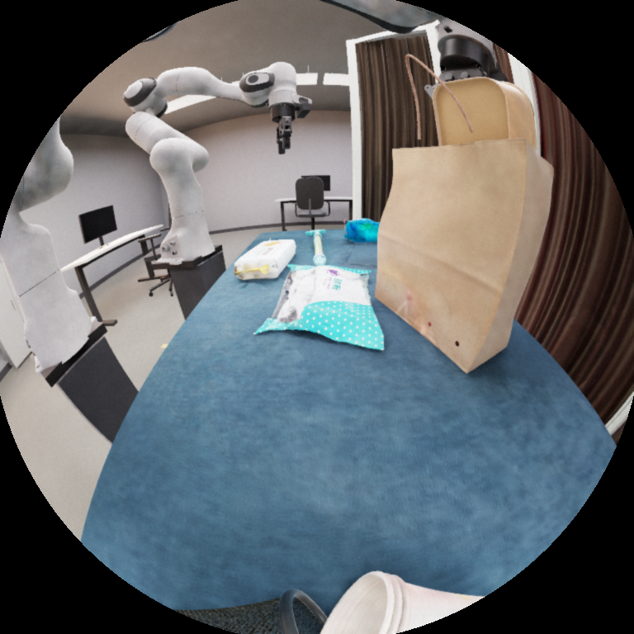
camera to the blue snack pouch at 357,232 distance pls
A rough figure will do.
69 cm.
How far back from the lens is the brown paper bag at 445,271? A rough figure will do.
22 cm.
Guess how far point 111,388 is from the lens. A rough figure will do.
31 cm.
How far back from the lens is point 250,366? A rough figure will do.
25 cm.
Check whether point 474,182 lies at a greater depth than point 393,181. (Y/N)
N.
